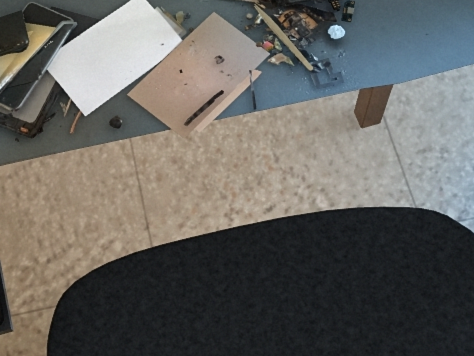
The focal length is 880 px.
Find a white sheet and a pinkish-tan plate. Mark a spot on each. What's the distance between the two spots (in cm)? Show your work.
White sheet: at (93, 74), depth ≈ 105.0 cm
Pinkish-tan plate: at (177, 100), depth ≈ 102.5 cm
Offset in the image plane ≈ 10.4 cm
Depth offset = 105.0 − 102.5 = 2.5 cm
Straight-line distance = √(offset in the image plane² + depth offset²) = √(10.4² + 2.5²) = 10.7 cm
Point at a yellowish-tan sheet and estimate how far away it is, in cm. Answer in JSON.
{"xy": [21, 60], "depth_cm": 105.3}
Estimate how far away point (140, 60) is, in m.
1.056
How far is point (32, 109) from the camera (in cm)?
103.4
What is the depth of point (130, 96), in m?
1.035
